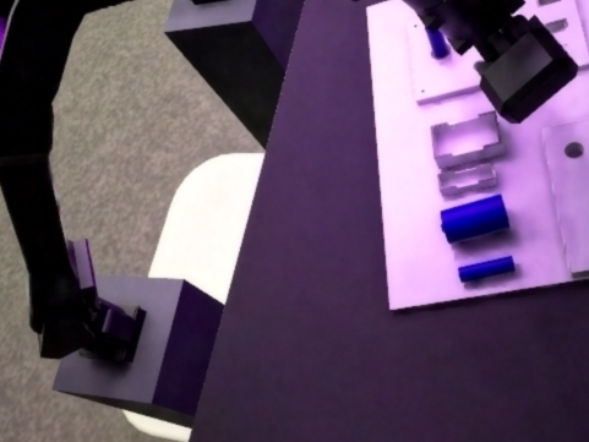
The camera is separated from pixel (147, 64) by 227.5 cm.
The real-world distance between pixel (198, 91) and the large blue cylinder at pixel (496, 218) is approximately 165.5 cm.
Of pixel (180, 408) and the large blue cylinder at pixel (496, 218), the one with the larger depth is pixel (180, 408).
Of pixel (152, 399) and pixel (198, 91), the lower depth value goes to pixel (152, 399).
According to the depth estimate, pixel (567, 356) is 54.4 cm from the camera.
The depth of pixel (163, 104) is 216.0 cm.
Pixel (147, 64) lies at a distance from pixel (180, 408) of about 173.7 cm.
